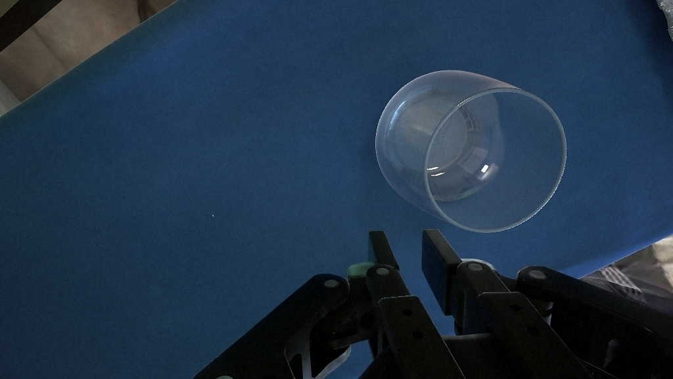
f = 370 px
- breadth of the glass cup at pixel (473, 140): 7 centimeters
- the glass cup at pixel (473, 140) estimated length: 10 centimeters
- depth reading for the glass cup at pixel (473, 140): 27 centimeters
